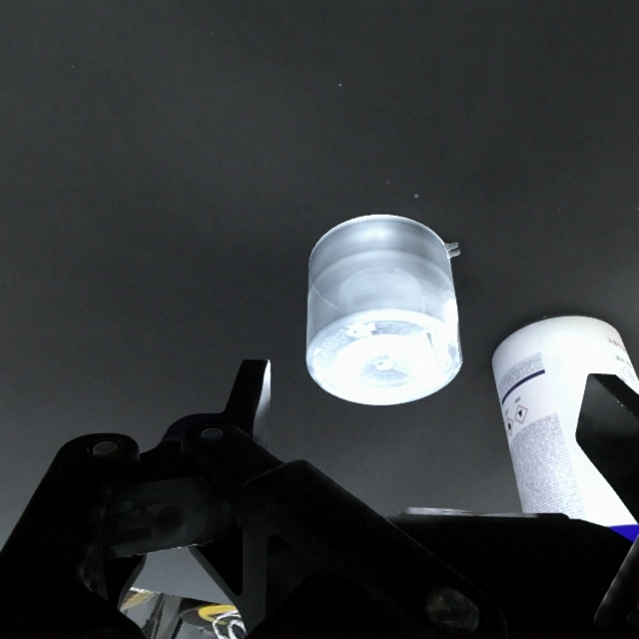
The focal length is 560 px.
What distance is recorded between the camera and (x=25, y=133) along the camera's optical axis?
0.20 metres

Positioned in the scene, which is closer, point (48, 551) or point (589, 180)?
point (48, 551)

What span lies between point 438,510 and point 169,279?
18.4 cm

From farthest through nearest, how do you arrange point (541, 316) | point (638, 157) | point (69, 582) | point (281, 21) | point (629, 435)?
point (541, 316)
point (638, 157)
point (281, 21)
point (629, 435)
point (69, 582)

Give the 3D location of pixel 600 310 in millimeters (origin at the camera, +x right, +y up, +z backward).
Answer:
(128, 4, -256)

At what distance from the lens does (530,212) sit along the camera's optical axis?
21.6cm

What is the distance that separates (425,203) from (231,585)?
155 mm

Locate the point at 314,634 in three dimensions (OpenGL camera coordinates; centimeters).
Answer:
(-0.1, -3.9, -7.0)

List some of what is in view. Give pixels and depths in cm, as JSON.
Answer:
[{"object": "clear cylindrical container", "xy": [375, 295], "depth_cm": 19.3}]

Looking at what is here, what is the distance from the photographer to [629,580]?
7.2cm

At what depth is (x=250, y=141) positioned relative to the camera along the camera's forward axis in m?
0.20

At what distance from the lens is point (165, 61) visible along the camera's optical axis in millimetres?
176

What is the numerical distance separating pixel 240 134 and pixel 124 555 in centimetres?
14.0

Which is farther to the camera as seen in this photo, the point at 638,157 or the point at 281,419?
the point at 281,419

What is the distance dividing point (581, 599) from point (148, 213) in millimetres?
195

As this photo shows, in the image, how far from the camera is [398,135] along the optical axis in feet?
0.63

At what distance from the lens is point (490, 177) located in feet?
0.67

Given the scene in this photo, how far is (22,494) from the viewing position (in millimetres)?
433
